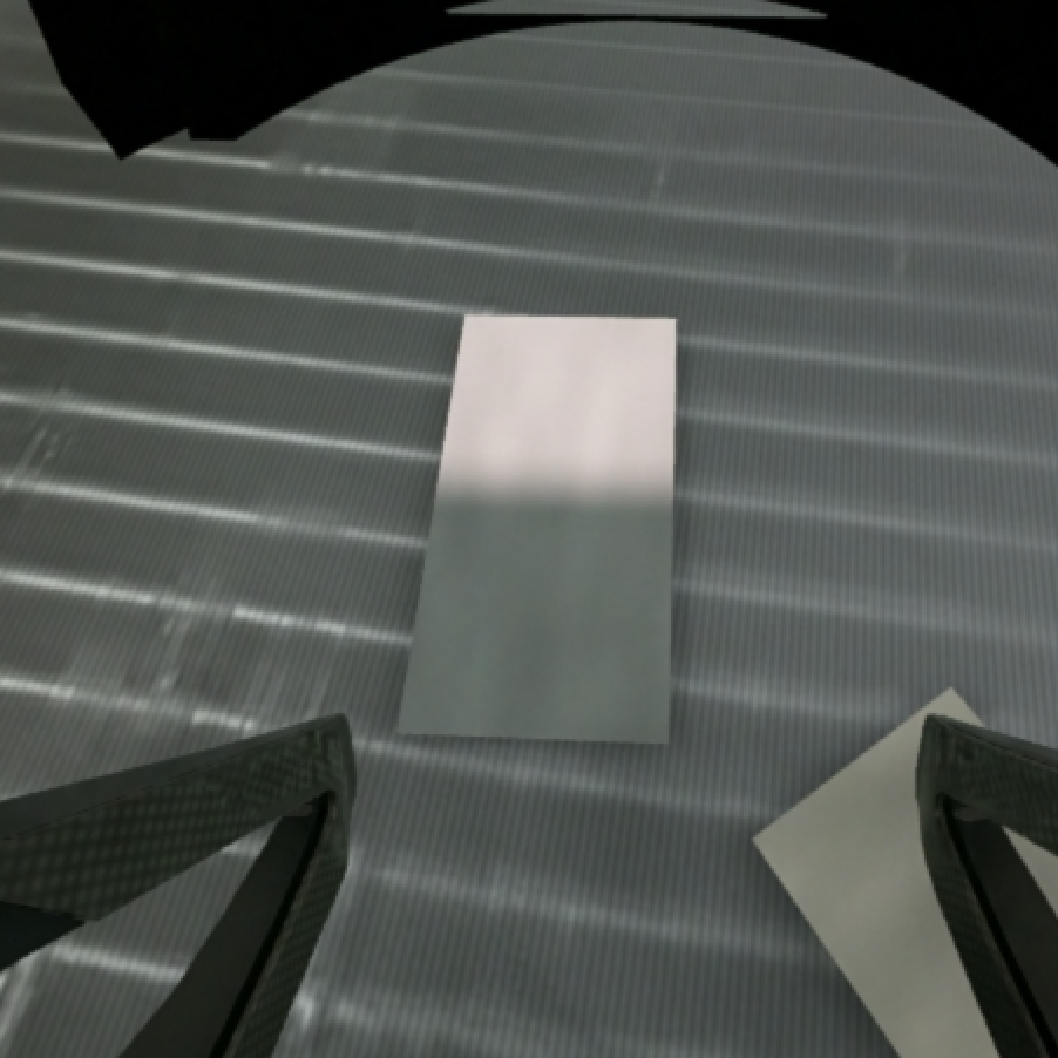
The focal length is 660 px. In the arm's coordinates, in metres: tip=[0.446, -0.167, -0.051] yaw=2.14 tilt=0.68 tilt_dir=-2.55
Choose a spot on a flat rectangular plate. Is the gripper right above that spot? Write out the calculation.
Flat rectangular plate: at (568, 444)
Spot straight below the gripper: (633, 769)
Gap right in the image ≈ -0.014 m
Gap up in the image ≈ 0.072 m
Image right, in the arm's axes = (cos(yaw), sin(yaw)) = (cos(2.14), sin(2.14)) = (-0.539, 0.842)
Image up, in the arm's axes = (-sin(yaw), cos(yaw)) = (-0.842, -0.539)
Move = gap right * image right + gap up * image up = -0.014 * (-0.539, 0.842) + 0.072 * (-0.842, -0.539) = (-0.053, -0.051) m
Goal = tip + move = (0.446, -0.167) + (-0.053, -0.051) = (0.393, -0.218) m
Length of the move = sqrt((-0.053)^2 + (-0.051)^2) = 0.074 m
Lined up (within 0.02 m)? 0.074 >= 0.02, so no
